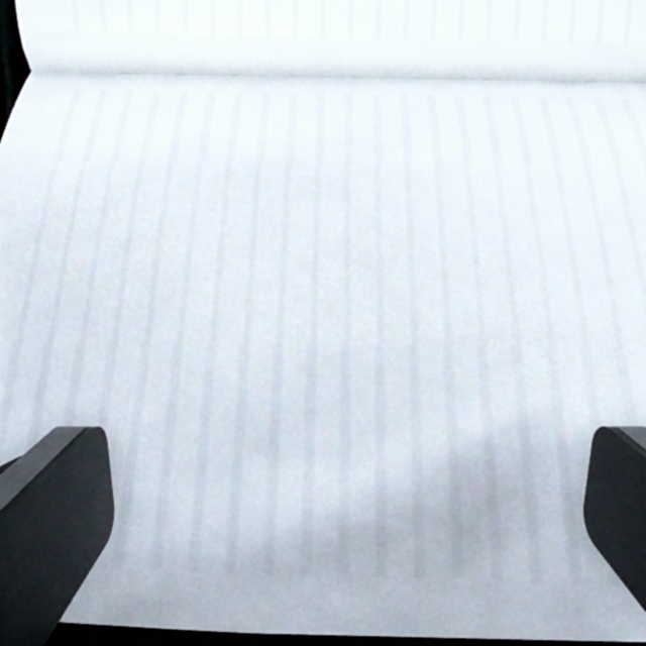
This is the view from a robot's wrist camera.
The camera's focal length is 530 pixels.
the surface at (247, 159) camera depth (inches) ... 6
front-most of the surface at (635, 617), the surface at (538, 68) ... surface at (635, 617)
the surface at (572, 458) distance from viewpoint (inches) ... 5
range to the surface at (247, 444) (inches) ... 5
the surface at (180, 258) depth estimate (inches) ... 5
the surface at (74, 259) distance to camera (inches) ... 5
